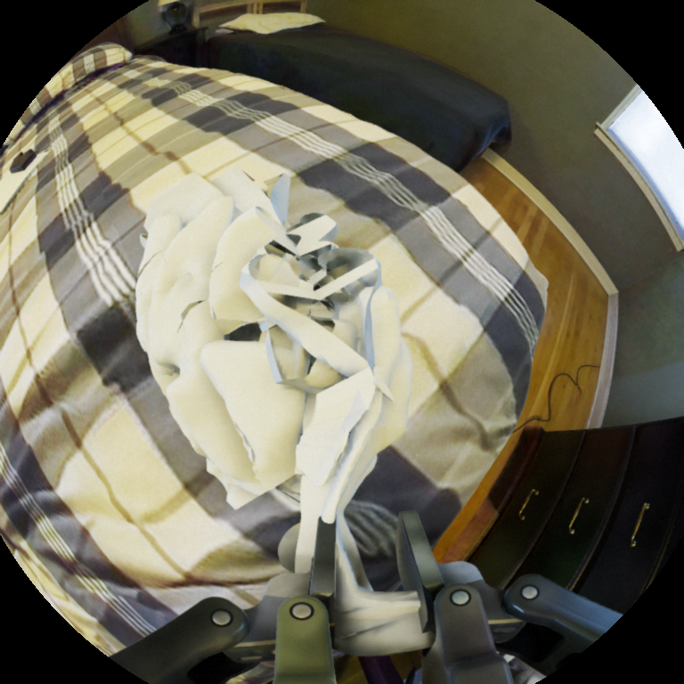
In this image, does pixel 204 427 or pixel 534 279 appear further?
pixel 534 279

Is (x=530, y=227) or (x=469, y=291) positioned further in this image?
(x=530, y=227)

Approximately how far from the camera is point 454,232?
0.32 meters

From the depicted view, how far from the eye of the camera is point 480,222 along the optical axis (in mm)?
337

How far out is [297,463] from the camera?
0.09m

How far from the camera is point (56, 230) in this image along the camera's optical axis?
21.5cm

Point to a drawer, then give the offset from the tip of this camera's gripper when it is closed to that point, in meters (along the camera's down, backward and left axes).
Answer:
(491, 565), offset (0.621, -0.459, -0.454)

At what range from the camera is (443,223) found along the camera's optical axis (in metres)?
0.32

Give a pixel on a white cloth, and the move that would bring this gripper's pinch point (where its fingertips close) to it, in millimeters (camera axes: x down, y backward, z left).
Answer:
[233,299], offset (-90, -23, 56)

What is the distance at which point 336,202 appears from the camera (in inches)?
11.24

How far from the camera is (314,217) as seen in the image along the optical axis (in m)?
0.16

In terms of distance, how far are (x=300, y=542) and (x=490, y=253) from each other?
0.39 m

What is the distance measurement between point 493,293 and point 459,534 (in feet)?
3.08

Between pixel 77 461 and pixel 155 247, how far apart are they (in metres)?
0.23

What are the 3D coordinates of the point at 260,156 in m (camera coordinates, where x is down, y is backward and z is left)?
(-0.240, -0.282, 0.105)

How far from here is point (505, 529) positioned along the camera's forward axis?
62.3 cm

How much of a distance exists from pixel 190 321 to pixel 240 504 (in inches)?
4.26

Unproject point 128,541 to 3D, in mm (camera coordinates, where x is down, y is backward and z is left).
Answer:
(189, -147, 202)

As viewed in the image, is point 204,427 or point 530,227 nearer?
point 204,427
